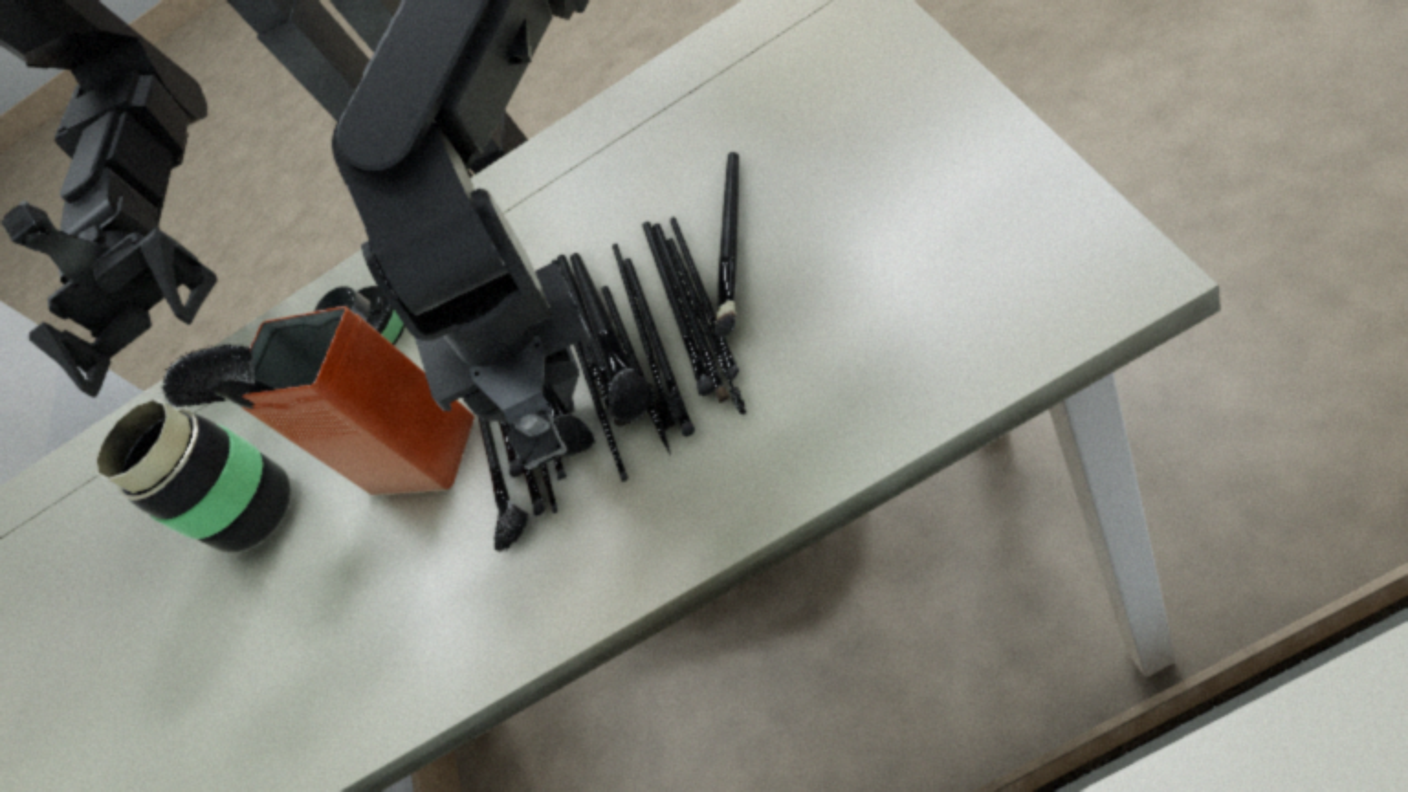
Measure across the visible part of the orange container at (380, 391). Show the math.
Physical span ~ 16.6 cm
Edge pixels: (256, 332), (458, 468)
Apparent span = sqrt((458 - 256)**2 + (468 - 332)**2) = 244 px
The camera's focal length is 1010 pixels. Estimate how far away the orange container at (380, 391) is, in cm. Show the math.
Depth = focal length * physical span / apparent span = 1010 * 16.6 / 244 = 68.7 cm
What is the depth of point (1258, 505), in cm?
120.4
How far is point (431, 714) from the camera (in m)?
0.631
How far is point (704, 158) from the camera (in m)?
0.808
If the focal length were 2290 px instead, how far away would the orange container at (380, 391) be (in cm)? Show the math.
Depth = focal length * physical span / apparent span = 2290 * 16.6 / 244 = 155.8 cm
